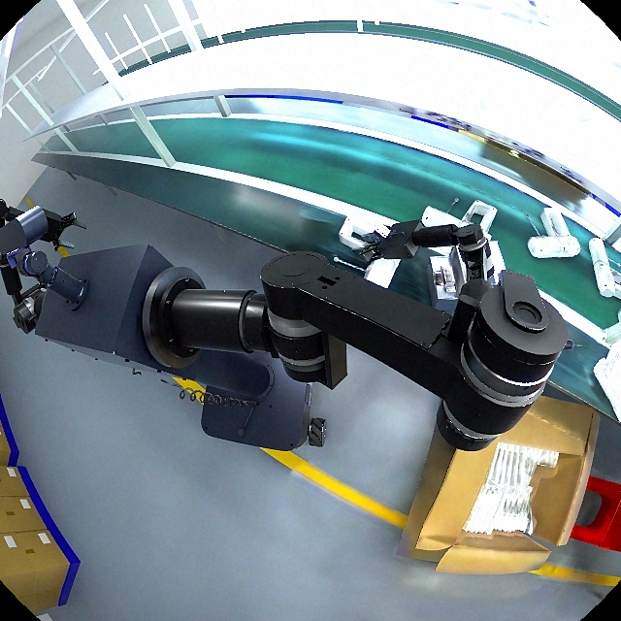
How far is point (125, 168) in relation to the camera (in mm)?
1369

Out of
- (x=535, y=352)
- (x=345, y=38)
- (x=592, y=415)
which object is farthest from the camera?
(x=592, y=415)

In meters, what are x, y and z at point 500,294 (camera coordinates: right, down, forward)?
(0.143, -0.012, 0.180)

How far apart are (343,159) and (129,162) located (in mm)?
1397

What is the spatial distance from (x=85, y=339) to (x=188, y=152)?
1.290 meters

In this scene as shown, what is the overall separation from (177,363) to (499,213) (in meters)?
1.031

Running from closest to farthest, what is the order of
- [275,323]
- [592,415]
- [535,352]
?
[535,352]
[275,323]
[592,415]

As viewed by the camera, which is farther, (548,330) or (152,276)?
(152,276)

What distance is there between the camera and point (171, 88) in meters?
0.660

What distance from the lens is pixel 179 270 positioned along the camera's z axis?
0.416 metres

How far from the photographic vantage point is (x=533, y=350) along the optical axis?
13.6 centimetres

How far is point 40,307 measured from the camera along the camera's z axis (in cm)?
48.4

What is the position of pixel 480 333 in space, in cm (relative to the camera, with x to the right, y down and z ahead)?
(11.6, 1.6, 16.9)

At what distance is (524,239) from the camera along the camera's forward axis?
738 millimetres

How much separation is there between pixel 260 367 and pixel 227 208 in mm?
637

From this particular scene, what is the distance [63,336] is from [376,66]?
846 mm

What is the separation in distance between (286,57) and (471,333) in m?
0.843

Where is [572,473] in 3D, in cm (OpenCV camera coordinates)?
(115.1, 71.3, 70.8)

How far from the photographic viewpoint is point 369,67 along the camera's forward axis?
1.540 ft

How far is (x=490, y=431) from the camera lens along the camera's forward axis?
185mm

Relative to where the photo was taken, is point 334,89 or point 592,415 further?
point 592,415

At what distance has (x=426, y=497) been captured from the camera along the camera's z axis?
1103mm

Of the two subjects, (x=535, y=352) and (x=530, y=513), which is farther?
(x=530, y=513)
